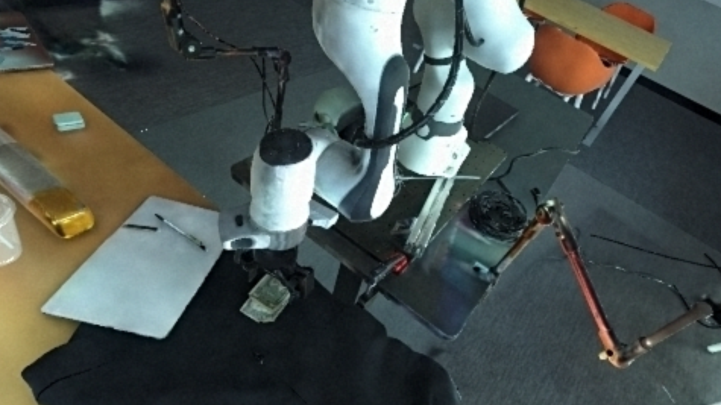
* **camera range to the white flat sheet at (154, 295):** 733 mm
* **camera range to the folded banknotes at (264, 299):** 778 mm
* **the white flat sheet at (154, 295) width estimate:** 299 mm
